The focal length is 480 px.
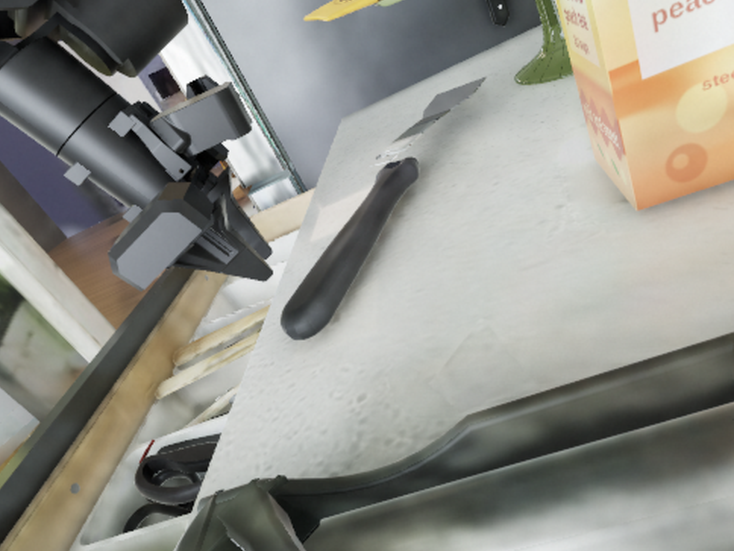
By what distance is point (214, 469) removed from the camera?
0.197 meters

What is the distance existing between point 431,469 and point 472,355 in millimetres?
80

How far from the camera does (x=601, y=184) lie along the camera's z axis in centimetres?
23.9

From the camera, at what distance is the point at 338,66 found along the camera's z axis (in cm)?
69.5

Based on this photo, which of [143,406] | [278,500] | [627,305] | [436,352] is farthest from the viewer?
[143,406]

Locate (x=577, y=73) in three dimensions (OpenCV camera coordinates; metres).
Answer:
(0.104, -0.100, 0.232)

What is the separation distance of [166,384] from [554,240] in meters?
0.441

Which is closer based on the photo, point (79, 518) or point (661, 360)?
point (661, 360)

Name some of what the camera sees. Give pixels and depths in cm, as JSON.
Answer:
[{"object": "drawer", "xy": [146, 345], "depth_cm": 53.5}, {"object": "black-handled utensil", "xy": [334, 267], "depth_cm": 25.8}, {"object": "wooden spatula", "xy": [193, 349], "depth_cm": 55.7}]

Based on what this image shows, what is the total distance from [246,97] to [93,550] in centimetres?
59.4

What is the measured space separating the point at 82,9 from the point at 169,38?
5.4cm

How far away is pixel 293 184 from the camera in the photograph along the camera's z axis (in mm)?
812

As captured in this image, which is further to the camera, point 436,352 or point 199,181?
point 199,181

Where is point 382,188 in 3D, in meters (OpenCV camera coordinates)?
(0.011, -0.058, 0.320)

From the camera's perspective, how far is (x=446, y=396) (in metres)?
0.170

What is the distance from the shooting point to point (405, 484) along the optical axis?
0.362 feet

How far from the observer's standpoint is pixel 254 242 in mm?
406

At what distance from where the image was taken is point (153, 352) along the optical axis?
1.760 feet
